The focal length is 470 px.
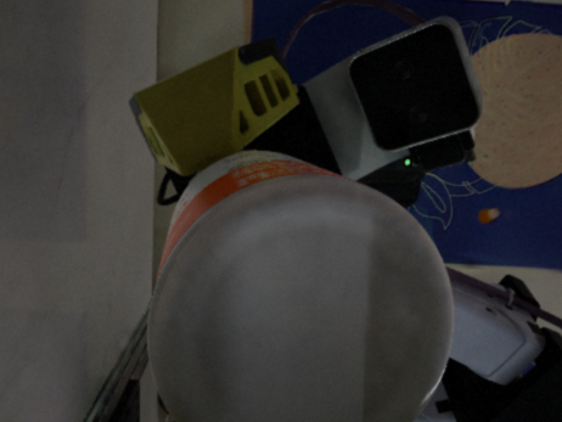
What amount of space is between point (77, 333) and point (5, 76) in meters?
0.241

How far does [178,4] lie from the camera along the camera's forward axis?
2.181 ft

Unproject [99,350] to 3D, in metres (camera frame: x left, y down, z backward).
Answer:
(0.185, 0.142, -0.478)

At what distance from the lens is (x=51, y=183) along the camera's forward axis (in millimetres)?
337

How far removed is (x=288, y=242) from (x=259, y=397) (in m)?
0.022

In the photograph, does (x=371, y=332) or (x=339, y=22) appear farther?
(x=339, y=22)

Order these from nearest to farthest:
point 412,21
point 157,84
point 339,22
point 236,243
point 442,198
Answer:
point 236,243
point 157,84
point 412,21
point 339,22
point 442,198

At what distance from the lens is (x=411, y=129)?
0.183m

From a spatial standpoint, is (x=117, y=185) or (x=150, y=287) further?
(x=150, y=287)

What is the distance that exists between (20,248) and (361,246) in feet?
0.979

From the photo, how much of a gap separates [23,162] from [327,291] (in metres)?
0.291

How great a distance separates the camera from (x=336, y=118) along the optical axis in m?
0.212

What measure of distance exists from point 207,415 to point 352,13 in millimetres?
701

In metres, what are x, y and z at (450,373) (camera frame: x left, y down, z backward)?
(-0.151, 0.145, -0.431)

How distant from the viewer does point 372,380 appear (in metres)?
0.068

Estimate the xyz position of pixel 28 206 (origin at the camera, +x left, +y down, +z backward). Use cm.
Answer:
(16.9, -0.3, -30.6)

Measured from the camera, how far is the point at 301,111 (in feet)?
0.621

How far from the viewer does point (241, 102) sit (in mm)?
128

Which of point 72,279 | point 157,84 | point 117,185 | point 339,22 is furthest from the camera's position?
point 339,22

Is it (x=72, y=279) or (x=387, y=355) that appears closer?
(x=387, y=355)

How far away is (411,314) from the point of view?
6.7 centimetres

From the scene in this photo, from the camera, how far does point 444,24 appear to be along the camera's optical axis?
0.533 ft
